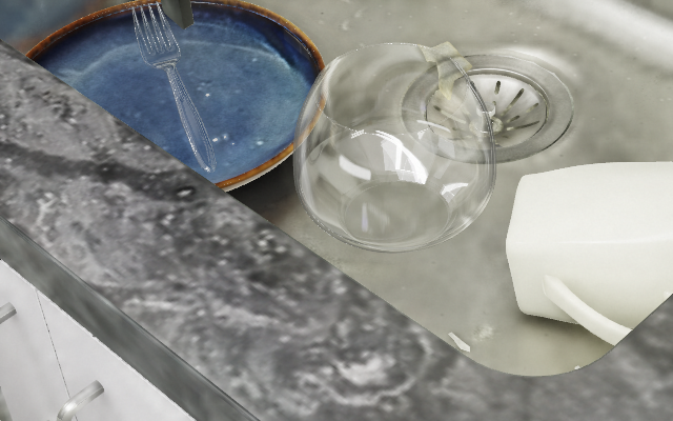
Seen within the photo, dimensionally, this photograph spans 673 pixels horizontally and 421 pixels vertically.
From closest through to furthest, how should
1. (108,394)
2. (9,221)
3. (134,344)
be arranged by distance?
(134,344) → (9,221) → (108,394)

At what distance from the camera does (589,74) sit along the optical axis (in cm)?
97.1

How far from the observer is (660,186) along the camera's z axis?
0.759 metres

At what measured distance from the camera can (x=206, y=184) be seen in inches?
27.71

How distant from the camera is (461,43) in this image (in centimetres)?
100.9

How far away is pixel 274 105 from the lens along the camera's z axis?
0.953 metres

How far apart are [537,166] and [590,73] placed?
0.096 metres

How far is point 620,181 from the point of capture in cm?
77.3

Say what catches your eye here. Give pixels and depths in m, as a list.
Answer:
- clear glass (409,116): 0.907 m
- clear fork (194,129): 0.923 m

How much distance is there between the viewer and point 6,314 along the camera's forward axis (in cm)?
78.0

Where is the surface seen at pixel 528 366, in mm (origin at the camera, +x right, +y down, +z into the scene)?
(105, 85, 787)

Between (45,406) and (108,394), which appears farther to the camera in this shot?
(45,406)

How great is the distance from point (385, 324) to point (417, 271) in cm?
22.3

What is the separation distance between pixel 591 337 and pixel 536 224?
75 mm

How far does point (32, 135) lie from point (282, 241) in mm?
159

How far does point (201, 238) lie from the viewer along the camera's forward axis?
26.62 inches

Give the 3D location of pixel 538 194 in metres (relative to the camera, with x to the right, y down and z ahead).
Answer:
(0.112, -0.009, 0.794)
